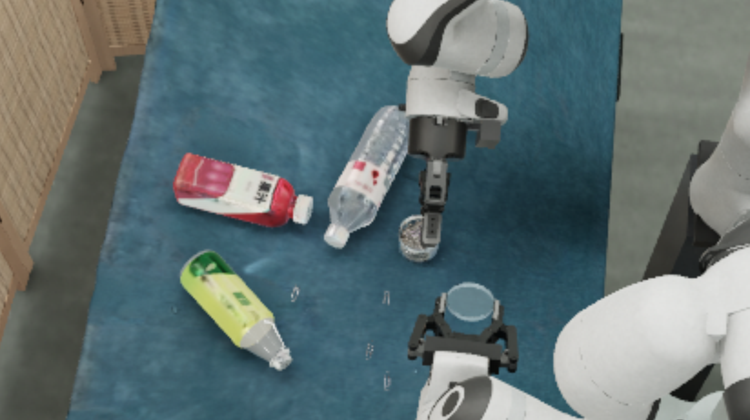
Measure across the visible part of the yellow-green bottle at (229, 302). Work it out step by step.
Physical size ≈ 19.9 cm
Opposite edges: (190, 258), (287, 366)
Size in pixels = √((287 - 190)² + (366 - 258)²) = 145 px
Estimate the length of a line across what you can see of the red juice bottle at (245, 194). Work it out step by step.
Physical size ≈ 17.1 cm
Opposite edges: (176, 176), (294, 207)
Size in pixels = √((294 - 176)² + (207 - 176)²) = 122 px
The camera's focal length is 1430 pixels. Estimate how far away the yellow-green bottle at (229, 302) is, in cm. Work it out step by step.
Depth = focal length × physical size / size in pixels = 1430 × 19.9 / 145 = 196.3 cm
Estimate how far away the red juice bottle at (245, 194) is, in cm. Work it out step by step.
Depth = focal length × physical size / size in pixels = 1430 × 17.1 / 122 = 200.4 cm
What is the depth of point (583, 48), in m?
2.20
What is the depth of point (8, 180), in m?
2.60
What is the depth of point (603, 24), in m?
2.22
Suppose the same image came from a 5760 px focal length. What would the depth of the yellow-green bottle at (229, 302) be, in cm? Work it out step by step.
Depth = focal length × physical size / size in pixels = 5760 × 19.9 / 145 = 790.5 cm
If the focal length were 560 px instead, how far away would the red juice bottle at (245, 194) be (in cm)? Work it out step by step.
Depth = focal length × physical size / size in pixels = 560 × 17.1 / 122 = 78.5 cm
